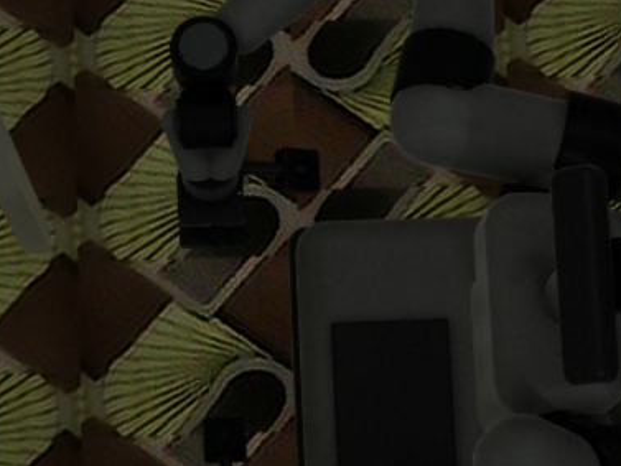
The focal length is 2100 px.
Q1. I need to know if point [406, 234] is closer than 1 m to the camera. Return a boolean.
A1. False

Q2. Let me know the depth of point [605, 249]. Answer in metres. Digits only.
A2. 1.70

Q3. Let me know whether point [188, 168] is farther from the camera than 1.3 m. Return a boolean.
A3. True

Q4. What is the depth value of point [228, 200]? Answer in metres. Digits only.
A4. 2.10

